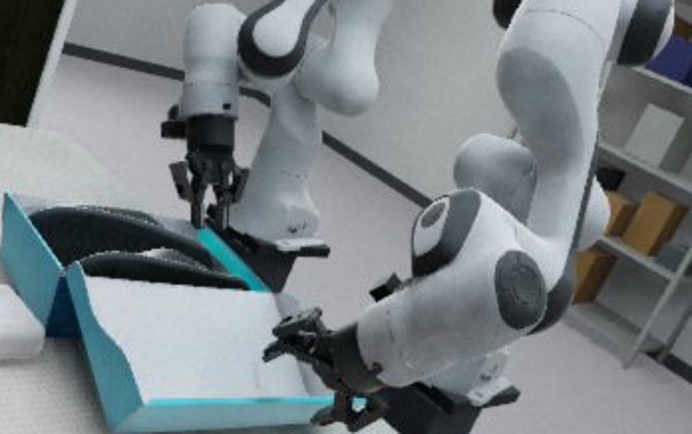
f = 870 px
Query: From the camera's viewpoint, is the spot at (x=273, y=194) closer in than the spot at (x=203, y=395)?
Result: no
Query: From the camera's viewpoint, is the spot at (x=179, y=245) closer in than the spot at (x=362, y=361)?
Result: no
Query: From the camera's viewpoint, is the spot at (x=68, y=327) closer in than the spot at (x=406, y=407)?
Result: yes
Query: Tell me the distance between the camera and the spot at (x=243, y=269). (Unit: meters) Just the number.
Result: 1.27
